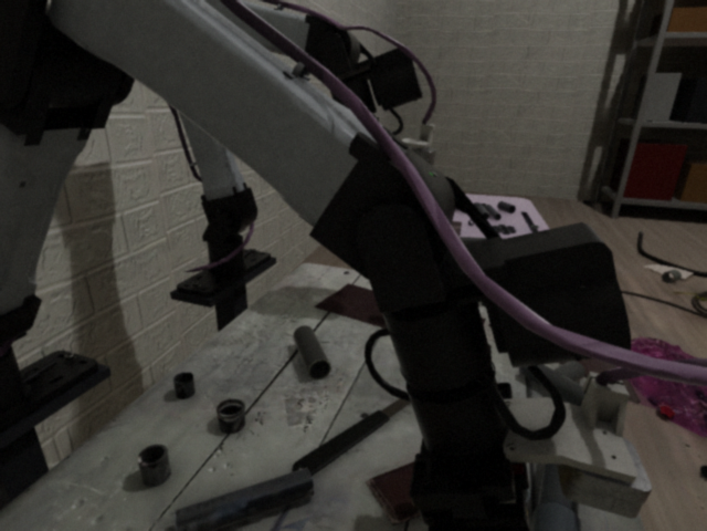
Which is the more faraway one, the spot at pixel (x=696, y=287) or the dark gray pipe at (x=207, y=511)? Use a full sentence.
Ranking the spot at pixel (x=696, y=287) and the dark gray pipe at (x=207, y=511) by depth, the farther comes out as the spot at pixel (x=696, y=287).
the depth at the short gray pipe stub at (x=159, y=467) (centimeters)? Use a full sentence.
Looking through the camera, the short gray pipe stub at (x=159, y=467) is about 37.2cm away.
Figure out whether the spot at pixel (x=652, y=343) or the spot at pixel (x=432, y=170) is nearer the camera. Use a full sentence.
Of the two, the spot at pixel (x=432, y=170) and the spot at pixel (x=652, y=343), the one nearest the camera is the spot at pixel (x=432, y=170).
The spot at pixel (x=603, y=420) or the spot at pixel (x=34, y=443), farther from camera? Use a full sentence.
Comparing the spot at pixel (x=603, y=420) with the spot at pixel (x=34, y=443), the object at greater depth is the spot at pixel (x=34, y=443).
I'd like to know how much farther the spot at pixel (x=72, y=247) is than the spot at pixel (x=0, y=358) from where the camera is. Answer in centimeters. Use a full sentence.
Compared with the spot at pixel (x=0, y=358), the spot at pixel (x=72, y=247) is farther from the lens by 30.5cm.
What's the length of the vector from the spot at pixel (x=696, y=287) to the short gray pipe stub at (x=159, y=467) (centimeters)? Use a full sentence.
Measured point to point, the spot at pixel (x=696, y=287) and the short gray pipe stub at (x=159, y=467) are 187.8cm apart.
how far away is the spot at pixel (x=72, y=247) from the dark gray pipe at (x=207, y=511)
Answer in centimeters. Use a full sentence.
The real-world distance between the dark gray pipe at (x=207, y=511) and the spot at pixel (x=72, y=247) is approximately 57.0cm.
